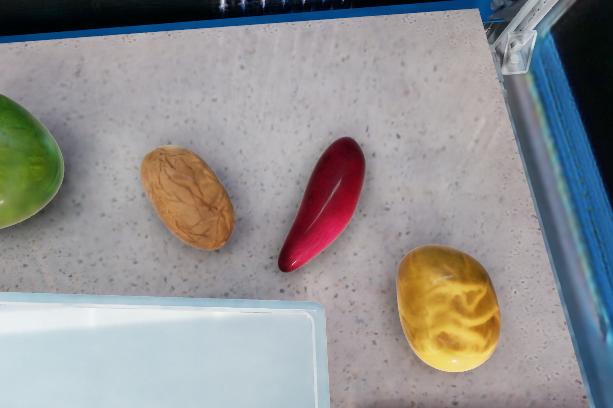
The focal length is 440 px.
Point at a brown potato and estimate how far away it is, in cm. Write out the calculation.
Pixel: (192, 207)
Edges: (154, 148), (222, 245)
Size in the image = √((222 − 154)² + (245 − 148)²) = 118 px
Real size ≈ 8.7 cm
Depth = focal length × real size ÷ size in the image = 440 × 8.7 ÷ 118 = 32.4 cm
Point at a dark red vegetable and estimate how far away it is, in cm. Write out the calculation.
Pixel: (320, 209)
Edges: (304, 264), (354, 140)
Size in the image = √((354 − 304)² + (264 − 140)²) = 134 px
Real size ≈ 10.2 cm
Depth = focal length × real size ÷ size in the image = 440 × 10.2 ÷ 134 = 33.5 cm
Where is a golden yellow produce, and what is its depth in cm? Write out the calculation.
Pixel: (453, 326)
Edges: (438, 244), (459, 371)
Size in the image = √((459 − 438)² + (371 − 244)²) = 129 px
Real size ≈ 8.4 cm
Depth = focal length × real size ÷ size in the image = 440 × 8.4 ÷ 129 = 28.7 cm
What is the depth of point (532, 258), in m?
0.346
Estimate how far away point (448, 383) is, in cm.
32.2
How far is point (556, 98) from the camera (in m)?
0.417
